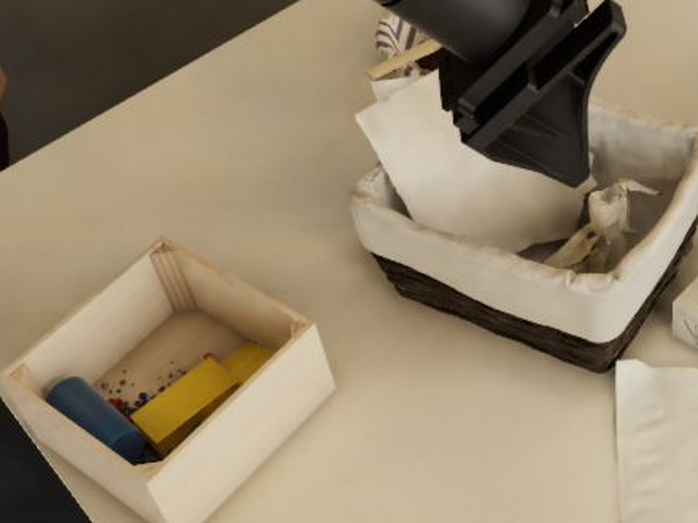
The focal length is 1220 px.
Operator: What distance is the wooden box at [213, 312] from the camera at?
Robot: 78 centimeters
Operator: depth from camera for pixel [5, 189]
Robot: 93 centimeters
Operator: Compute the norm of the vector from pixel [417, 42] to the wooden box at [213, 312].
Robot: 30 centimeters
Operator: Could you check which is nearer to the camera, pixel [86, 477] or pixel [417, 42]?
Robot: pixel [86, 477]
